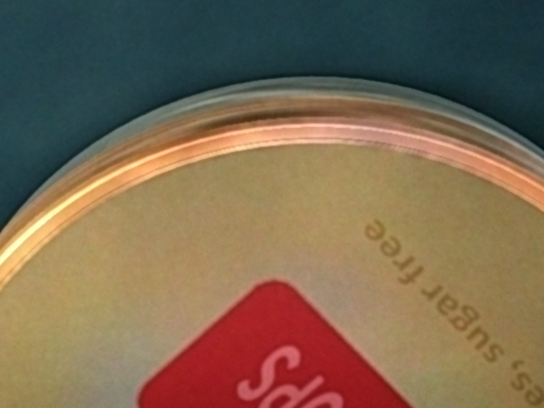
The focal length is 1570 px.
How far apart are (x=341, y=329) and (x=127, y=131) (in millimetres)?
27

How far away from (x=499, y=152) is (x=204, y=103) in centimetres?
2.8

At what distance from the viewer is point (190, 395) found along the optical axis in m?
0.136

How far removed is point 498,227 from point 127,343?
0.033m

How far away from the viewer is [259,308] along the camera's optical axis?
0.134m

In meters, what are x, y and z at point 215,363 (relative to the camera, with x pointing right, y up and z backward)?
(-0.005, -0.014, -0.136)

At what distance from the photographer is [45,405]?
0.449 feet

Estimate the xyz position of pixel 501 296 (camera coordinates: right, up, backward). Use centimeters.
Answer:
(2.0, -0.8, -13.4)

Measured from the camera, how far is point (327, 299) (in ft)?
0.440

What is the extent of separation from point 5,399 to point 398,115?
0.041 m

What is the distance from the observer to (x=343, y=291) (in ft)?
0.439

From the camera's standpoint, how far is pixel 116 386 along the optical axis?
136 mm

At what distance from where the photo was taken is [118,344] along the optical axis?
0.135m

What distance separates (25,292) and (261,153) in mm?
23

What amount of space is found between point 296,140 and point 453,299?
0.019 metres

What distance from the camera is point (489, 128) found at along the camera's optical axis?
5.54 inches

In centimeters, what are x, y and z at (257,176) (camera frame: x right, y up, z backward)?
(-0.1, 0.2, -13.2)

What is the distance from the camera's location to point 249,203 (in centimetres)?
13.2
